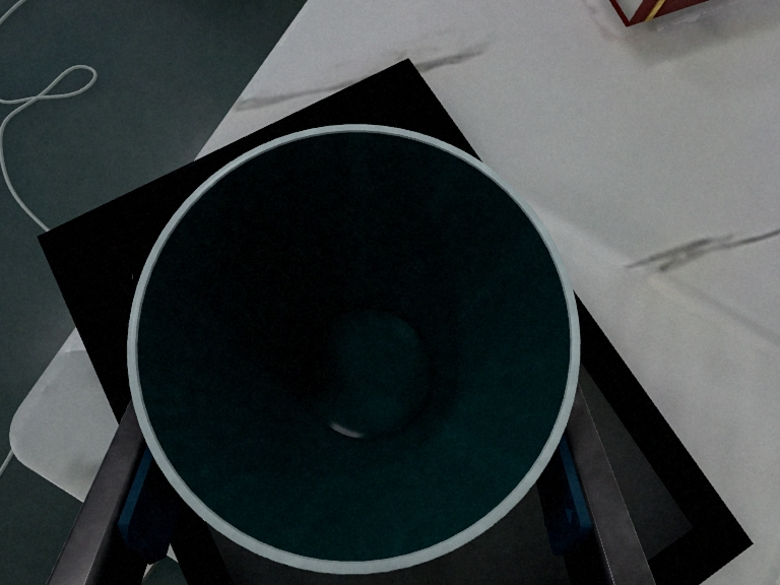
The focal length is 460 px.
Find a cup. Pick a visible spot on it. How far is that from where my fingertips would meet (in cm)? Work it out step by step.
Where the fingertips would meet: pixel (362, 332), depth ≈ 12.5 cm
Cup: pixel (391, 376), depth ≈ 20.4 cm
Ahead = object depth − fingertip depth = 20.4 − 12.5 = 7.9 cm
Right of the fingertips ≈ 1.0 cm
Down from the fingertips ≈ 2.6 cm
Straight-line distance = √(ahead² + right² + down²) = √(7.9² + 1.0² + 2.6²) = 8.4 cm
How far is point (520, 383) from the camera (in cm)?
10.6
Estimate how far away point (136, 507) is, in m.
0.08
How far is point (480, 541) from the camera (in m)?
0.22
